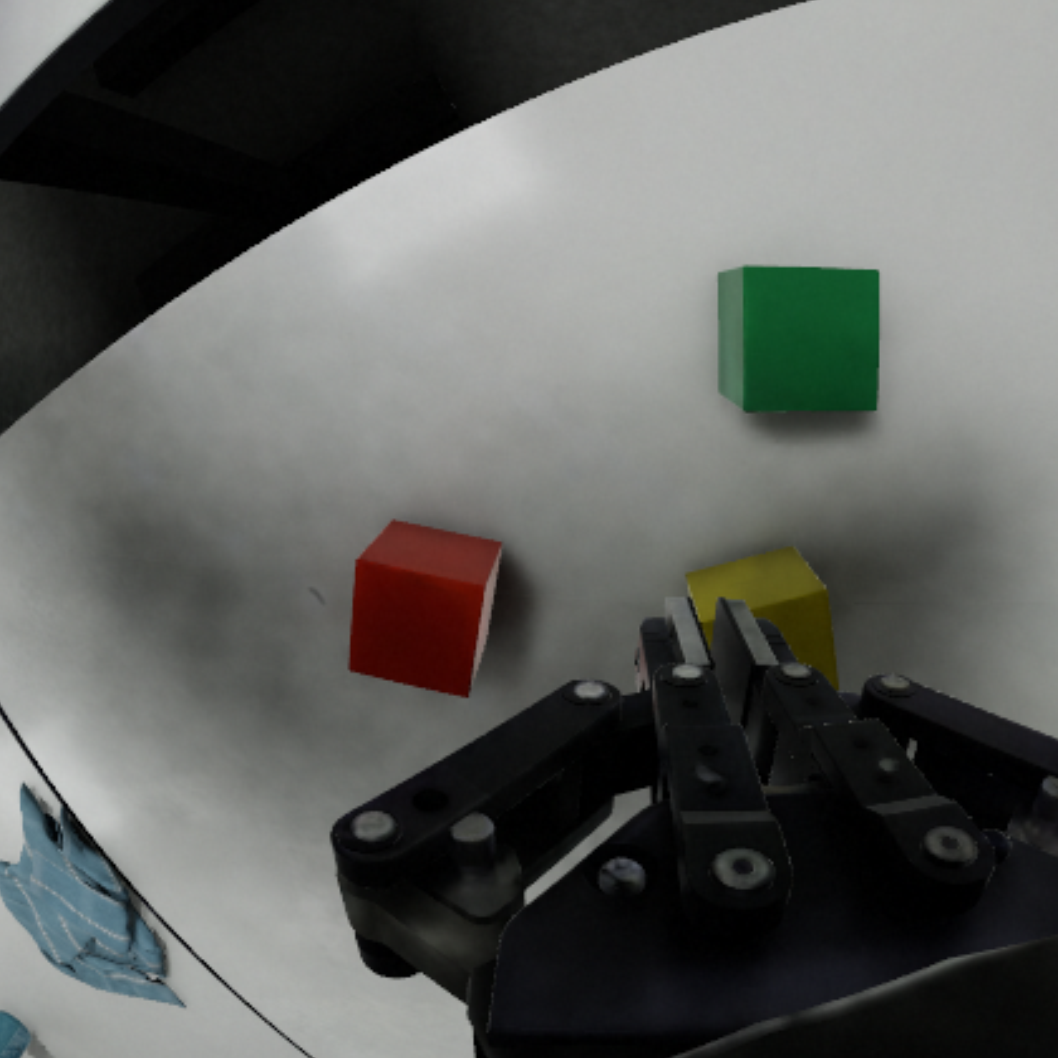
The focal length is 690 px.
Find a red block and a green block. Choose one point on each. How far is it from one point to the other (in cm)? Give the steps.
Red block: at (454, 580), depth ≈ 24.3 cm
Green block: at (779, 353), depth ≈ 22.1 cm
Offset in the image plane ≈ 13.7 cm
Depth offset = 24.3 − 22.1 = 2.2 cm
Straight-line distance = √(offset in the image plane² + depth offset²) = √(13.7² + 2.2²) = 13.9 cm
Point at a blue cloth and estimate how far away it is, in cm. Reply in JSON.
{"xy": [84, 885], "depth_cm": 34.4}
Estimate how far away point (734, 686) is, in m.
0.140
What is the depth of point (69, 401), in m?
0.281
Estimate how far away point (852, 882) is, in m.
0.068
